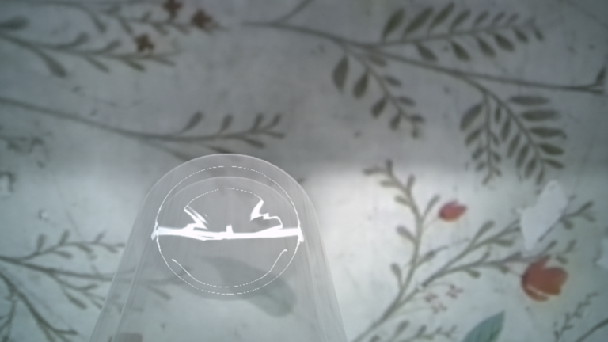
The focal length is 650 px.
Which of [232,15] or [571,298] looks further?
[571,298]

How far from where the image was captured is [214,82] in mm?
141

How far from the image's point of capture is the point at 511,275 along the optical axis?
0.542ft

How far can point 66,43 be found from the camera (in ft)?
0.45

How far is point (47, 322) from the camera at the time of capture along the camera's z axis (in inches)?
6.27

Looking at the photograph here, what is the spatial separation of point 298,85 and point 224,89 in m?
0.02

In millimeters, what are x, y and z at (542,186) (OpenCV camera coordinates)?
(58, 4, 157)

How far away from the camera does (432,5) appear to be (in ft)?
0.46

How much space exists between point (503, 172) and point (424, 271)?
3.2 centimetres

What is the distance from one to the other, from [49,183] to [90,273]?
0.02m

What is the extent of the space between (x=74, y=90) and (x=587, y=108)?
0.381 feet

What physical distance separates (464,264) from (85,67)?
0.333ft

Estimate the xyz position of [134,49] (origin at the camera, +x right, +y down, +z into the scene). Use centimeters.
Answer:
(-3.6, -2.6, 13.8)

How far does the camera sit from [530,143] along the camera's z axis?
15.3cm

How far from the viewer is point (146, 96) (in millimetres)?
141

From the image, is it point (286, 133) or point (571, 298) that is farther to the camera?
point (571, 298)

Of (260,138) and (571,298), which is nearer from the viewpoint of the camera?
(260,138)

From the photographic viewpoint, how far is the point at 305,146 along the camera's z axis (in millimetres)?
148

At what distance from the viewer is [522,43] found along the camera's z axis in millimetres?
144

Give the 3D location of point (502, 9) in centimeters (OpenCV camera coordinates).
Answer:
(4.3, -3.5, 14.1)
